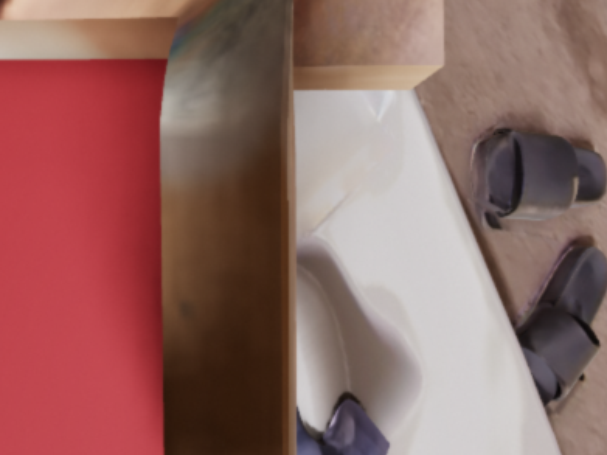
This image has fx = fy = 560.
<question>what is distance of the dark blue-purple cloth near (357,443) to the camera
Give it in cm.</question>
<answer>52.8 centimetres</answer>
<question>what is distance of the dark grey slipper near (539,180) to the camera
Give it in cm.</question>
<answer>74.9 centimetres</answer>
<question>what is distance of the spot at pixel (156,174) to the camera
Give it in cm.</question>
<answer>19.2 centimetres</answer>
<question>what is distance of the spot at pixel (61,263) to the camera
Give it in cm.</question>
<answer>18.9 centimetres</answer>
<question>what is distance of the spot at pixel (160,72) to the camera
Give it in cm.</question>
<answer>19.3 centimetres</answer>
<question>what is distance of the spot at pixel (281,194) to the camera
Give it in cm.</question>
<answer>14.1 centimetres</answer>
